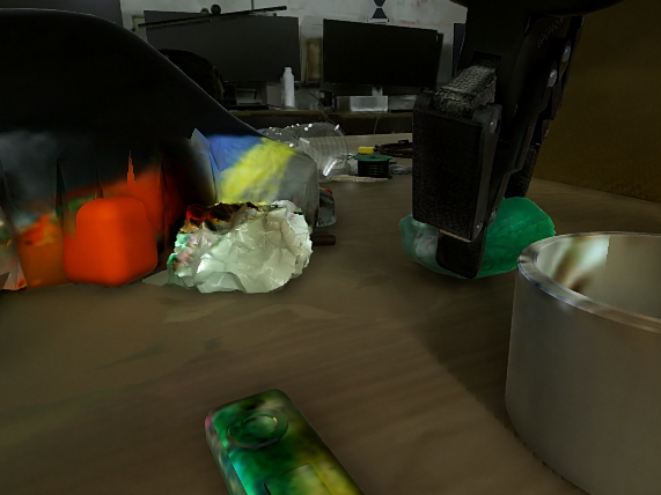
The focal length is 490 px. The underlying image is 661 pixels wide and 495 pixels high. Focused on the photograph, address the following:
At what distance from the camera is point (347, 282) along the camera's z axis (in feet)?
0.885

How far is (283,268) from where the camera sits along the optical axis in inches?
10.24

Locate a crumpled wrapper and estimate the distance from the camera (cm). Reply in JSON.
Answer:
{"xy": [283, 242], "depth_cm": 27.9}

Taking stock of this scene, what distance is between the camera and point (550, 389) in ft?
0.411

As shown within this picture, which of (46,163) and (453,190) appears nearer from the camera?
(453,190)

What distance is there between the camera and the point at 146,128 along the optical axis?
280 millimetres

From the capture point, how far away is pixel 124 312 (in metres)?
0.242

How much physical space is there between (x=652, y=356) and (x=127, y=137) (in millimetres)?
262

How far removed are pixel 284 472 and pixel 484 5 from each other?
6.09 inches

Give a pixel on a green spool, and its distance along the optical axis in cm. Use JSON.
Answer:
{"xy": [380, 165], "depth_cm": 58.9}

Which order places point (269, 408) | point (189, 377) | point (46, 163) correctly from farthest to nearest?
1. point (46, 163)
2. point (189, 377)
3. point (269, 408)

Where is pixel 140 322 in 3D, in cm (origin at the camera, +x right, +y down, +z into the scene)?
(-8.7, 3.5, 23.1)

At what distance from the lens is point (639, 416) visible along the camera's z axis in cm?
10.7

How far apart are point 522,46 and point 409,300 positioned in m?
0.128

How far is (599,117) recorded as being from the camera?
48.8 centimetres

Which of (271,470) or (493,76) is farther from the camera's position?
(493,76)

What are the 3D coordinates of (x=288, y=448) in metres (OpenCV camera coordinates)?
(-0.010, 0.050, 0.123)

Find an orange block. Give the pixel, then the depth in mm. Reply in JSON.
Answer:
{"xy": [124, 248], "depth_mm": 265}

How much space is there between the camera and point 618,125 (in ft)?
1.534

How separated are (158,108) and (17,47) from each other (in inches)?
2.86
